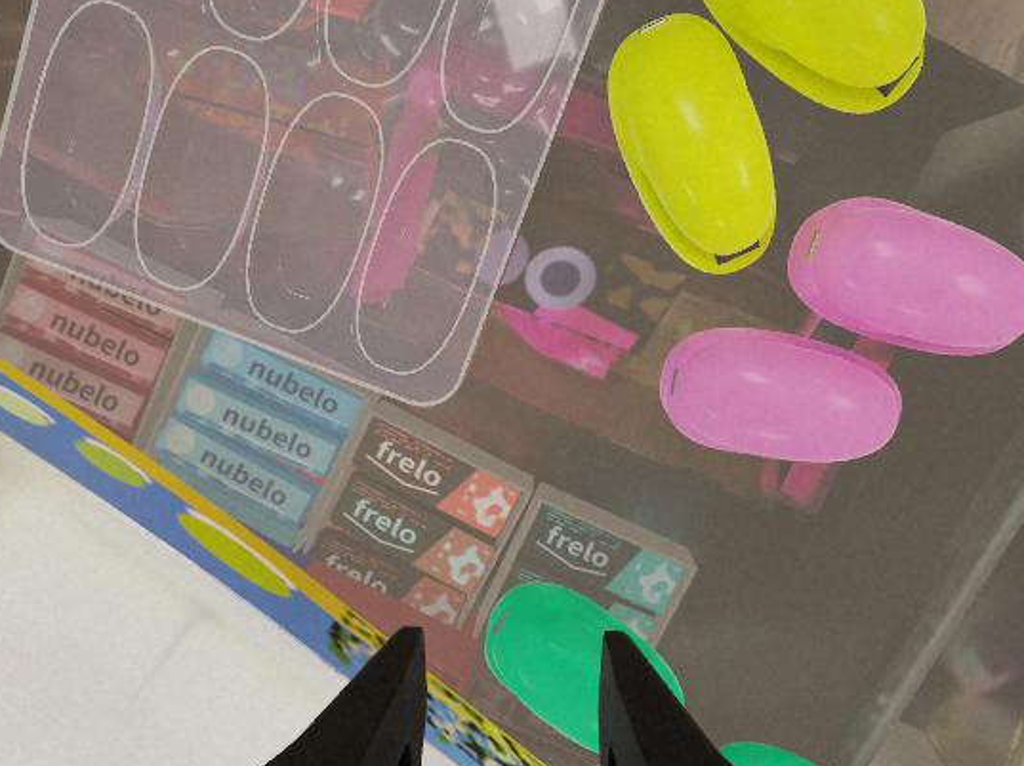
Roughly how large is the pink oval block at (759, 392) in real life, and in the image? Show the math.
Actual span ≈ 5.6 cm
Opposite edges: (661, 376), (899, 415)
Apparent span = √((899 - 661)² + (415 - 376)²) = 241 px
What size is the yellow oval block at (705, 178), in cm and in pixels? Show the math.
Actual span ≈ 5.9 cm
Opposite edges: (648, 23), (738, 268)
Apparent span = √((738 - 648)² + (268 - 23)²) = 261 px
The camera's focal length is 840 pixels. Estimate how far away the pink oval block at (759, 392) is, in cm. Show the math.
Depth = focal length × actual span / apparent span = 840 × 5.6 / 241 = 19.5 cm
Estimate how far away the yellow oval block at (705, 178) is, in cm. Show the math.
Depth = focal length × actual span / apparent span = 840 × 5.9 / 261 = 19.0 cm
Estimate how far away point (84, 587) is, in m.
0.236
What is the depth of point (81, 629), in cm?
23.9
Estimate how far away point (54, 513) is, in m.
0.231
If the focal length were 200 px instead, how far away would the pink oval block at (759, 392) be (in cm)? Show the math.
Depth = focal length × actual span / apparent span = 200 × 5.6 / 241 = 4.6 cm
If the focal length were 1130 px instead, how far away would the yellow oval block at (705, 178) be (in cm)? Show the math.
Depth = focal length × actual span / apparent span = 1130 × 5.9 / 261 = 25.5 cm
